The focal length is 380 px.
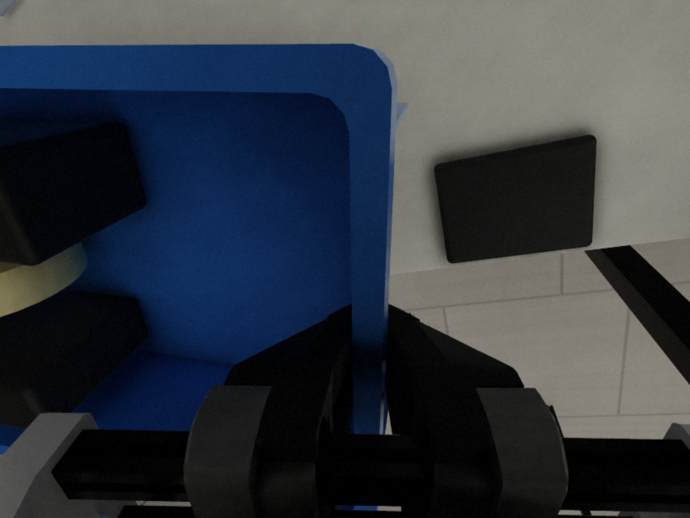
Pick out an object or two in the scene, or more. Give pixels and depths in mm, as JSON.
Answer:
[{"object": "black rectangular slab", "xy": [529, 202], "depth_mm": 225}]

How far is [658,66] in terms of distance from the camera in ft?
0.617

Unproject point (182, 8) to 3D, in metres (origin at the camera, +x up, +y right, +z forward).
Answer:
(0.143, -0.092, 0.220)

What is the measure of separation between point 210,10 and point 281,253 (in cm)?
14.9

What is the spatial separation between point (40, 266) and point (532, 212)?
25.4 centimetres

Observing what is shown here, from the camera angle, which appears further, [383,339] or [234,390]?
[383,339]

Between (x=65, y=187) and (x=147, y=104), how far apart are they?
0.156 feet

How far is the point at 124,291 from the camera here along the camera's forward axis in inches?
8.67

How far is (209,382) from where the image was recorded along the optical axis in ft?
0.719

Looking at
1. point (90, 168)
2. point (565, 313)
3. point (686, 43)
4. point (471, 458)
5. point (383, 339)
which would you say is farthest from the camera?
point (565, 313)

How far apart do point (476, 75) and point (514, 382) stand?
18.3 centimetres

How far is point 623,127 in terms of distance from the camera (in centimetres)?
20.4

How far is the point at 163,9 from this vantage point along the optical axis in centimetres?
22.2

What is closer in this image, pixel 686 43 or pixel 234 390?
pixel 234 390

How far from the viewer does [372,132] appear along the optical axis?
0.081 meters

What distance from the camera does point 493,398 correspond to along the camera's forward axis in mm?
78

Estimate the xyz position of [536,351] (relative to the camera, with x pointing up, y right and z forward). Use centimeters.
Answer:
(-28.7, 59.5, 114.3)

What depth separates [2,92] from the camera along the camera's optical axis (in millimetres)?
175
